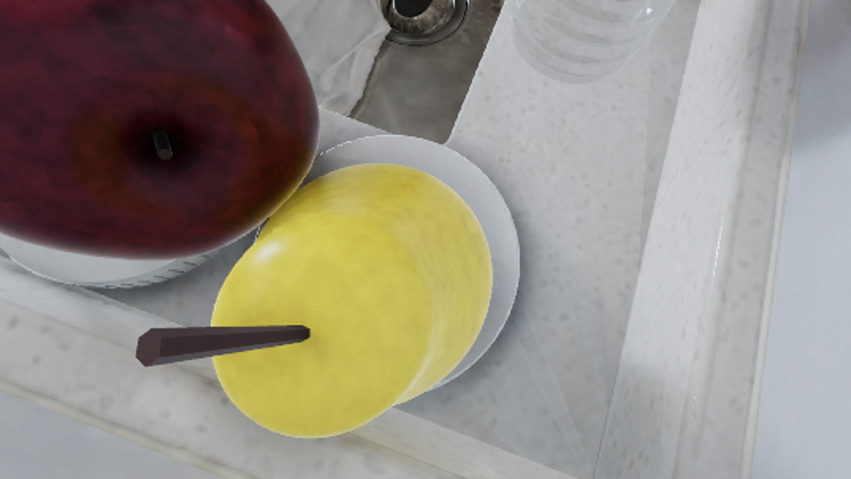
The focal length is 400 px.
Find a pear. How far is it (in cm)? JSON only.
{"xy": [327, 337], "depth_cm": 5.6}
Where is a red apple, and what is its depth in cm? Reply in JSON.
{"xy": [171, 127], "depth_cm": 8.5}
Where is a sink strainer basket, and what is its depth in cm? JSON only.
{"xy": [403, 15], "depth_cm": 43.2}
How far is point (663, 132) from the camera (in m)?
0.17
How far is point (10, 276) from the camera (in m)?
0.11
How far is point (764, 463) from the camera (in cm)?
9.1
